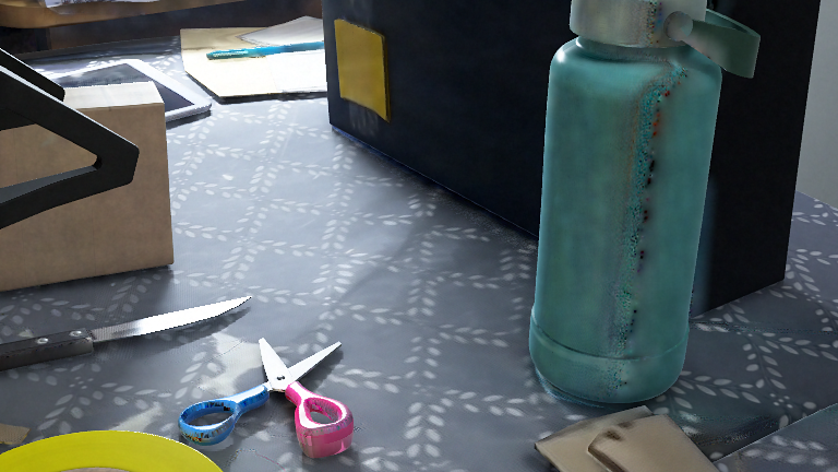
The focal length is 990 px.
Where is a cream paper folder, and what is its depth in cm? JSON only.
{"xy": [230, 70], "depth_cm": 106.6}
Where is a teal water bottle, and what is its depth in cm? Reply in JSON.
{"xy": [618, 106], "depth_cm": 49.4}
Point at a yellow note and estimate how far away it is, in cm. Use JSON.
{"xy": [361, 67], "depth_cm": 87.6}
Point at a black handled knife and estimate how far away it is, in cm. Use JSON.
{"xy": [25, 357], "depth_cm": 59.4}
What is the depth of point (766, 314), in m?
0.68
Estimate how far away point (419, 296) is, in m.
0.69
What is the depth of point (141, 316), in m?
0.66
